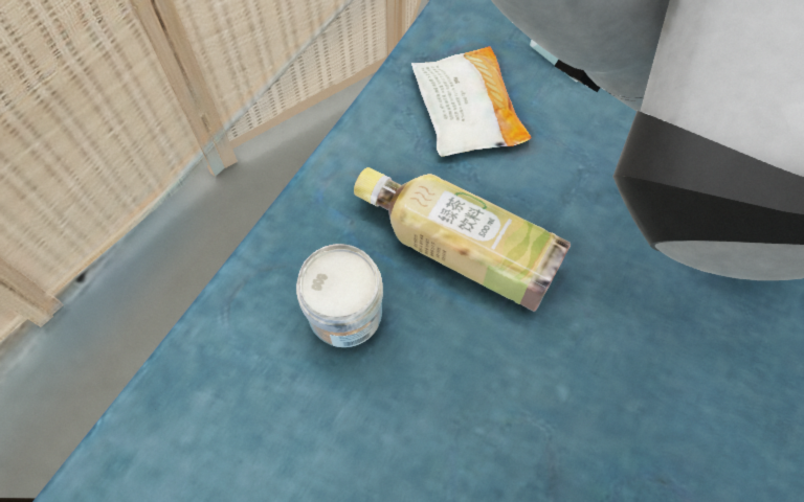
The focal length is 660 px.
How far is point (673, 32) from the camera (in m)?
0.255
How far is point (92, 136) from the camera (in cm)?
117.9
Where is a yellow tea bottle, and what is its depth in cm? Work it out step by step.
Position in the image: (517, 252)
Edges: (373, 187), (553, 277)
Size in pixels = sqrt((553 - 373)^2 + (277 - 187)^2) = 201 px
Physical size ≈ 18.5 cm
Distance from the camera = focal length * physical size / size in pixels = 660 * 18.5 / 201 = 60.7 cm
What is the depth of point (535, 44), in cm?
74.3
